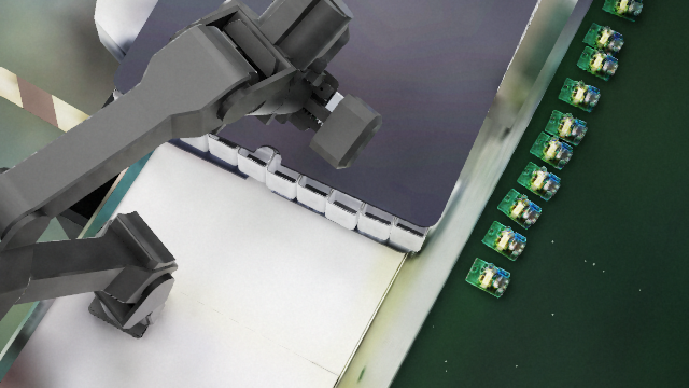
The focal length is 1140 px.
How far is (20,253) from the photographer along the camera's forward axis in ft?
2.766

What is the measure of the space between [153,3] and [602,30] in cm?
93.4

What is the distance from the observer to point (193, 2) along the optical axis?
128.1 centimetres

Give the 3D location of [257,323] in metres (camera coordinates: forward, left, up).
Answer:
(1.214, 0.092, -0.138)

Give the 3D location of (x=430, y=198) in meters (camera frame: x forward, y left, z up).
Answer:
(1.216, -0.091, -0.005)

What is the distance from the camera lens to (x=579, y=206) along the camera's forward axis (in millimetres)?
1305

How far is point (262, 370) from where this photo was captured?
119.7cm

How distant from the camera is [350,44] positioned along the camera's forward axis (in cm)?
127.5

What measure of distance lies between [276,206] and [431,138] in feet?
0.613

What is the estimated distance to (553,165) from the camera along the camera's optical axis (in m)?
1.317

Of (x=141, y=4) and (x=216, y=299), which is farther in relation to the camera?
(x=141, y=4)

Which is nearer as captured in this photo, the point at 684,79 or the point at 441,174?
the point at 441,174

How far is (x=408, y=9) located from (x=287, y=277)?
1.099ft

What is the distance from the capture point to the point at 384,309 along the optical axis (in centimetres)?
122.9

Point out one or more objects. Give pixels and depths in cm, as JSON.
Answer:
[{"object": "open case", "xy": [262, 156], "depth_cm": 126.3}, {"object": "green circuit board", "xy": [493, 276], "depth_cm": 126.0}]

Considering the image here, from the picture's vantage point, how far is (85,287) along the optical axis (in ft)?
3.352

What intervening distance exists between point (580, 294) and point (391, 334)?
222 mm

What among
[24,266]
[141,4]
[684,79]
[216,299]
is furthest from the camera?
[141,4]
